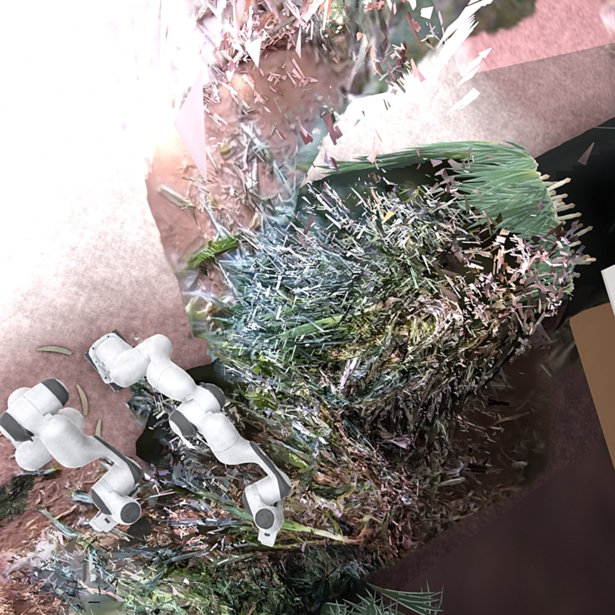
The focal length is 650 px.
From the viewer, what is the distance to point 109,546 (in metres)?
2.598

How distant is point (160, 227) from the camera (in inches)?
119.35

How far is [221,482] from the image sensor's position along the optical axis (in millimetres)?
2673

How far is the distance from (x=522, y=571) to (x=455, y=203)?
7.004 ft

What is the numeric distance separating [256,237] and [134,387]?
37.21 inches

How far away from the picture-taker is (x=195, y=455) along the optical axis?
270.1cm

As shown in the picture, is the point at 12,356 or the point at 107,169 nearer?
the point at 12,356

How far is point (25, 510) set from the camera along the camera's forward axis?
8.382 feet

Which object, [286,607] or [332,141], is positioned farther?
[332,141]

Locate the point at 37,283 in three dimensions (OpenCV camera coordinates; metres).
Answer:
(-1.131, -0.100, 2.730)

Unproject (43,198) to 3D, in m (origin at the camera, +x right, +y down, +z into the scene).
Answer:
(-1.134, -0.467, 2.797)

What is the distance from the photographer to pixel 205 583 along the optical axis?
8.083ft

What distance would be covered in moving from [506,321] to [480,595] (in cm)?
157.0

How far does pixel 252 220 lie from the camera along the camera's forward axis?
10.559ft

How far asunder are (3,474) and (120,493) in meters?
0.690

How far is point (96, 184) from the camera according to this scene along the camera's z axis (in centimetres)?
292.0

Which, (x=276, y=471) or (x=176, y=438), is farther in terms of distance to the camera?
(x=176, y=438)
